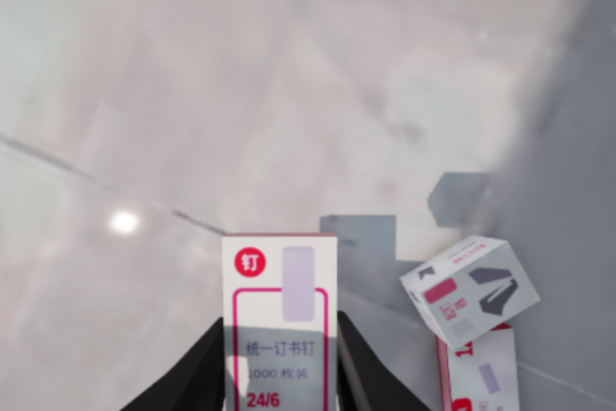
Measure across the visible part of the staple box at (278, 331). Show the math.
Physical span ≈ 3.8 cm
Edge pixels: (223, 331), (337, 331)
Apparent span = 337 - 223 = 114 px
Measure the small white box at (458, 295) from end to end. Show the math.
Physical span ≈ 5.6 cm
Edge pixels: (421, 317), (517, 260)
Apparent span = sqrt((517 - 421)^2 + (317 - 260)^2) = 112 px
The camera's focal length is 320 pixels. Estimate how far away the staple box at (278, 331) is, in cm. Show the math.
Distance from the camera = focal length * physical span / apparent span = 320 * 3.8 / 114 = 10.7 cm
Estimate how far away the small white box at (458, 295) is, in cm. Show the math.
Distance from the camera = focal length * physical span / apparent span = 320 * 5.6 / 112 = 16.0 cm
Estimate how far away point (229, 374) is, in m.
0.11
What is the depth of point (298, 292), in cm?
10.5
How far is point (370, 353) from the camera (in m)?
0.08
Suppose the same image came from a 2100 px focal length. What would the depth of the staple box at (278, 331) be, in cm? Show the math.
Distance from the camera = focal length * physical span / apparent span = 2100 * 3.8 / 114 = 70.0 cm
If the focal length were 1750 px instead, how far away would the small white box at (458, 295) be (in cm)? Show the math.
Distance from the camera = focal length * physical span / apparent span = 1750 * 5.6 / 112 = 87.5 cm
